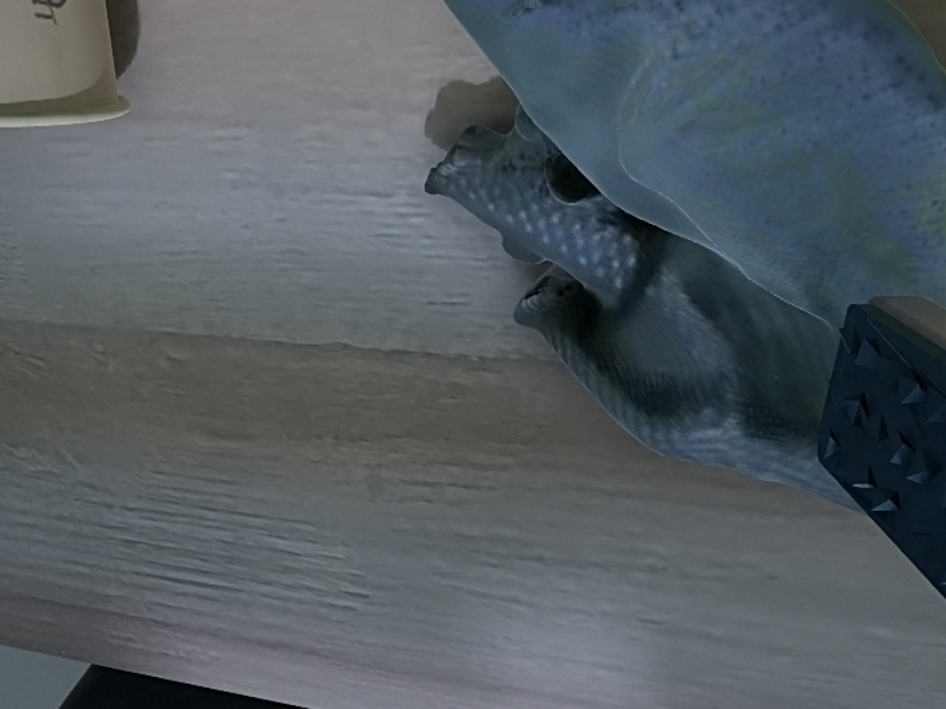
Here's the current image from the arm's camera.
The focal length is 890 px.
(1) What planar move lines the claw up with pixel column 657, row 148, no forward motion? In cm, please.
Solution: right by 4.3, then up by 1.6
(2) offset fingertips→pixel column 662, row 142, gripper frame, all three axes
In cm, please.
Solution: right by 4.4, then up by 1.7, then forward by 5.6
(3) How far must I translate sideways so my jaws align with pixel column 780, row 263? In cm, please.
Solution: right by 6.4
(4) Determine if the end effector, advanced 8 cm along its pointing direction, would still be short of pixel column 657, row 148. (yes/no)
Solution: no
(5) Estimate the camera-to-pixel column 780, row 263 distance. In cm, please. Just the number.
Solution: 14.4
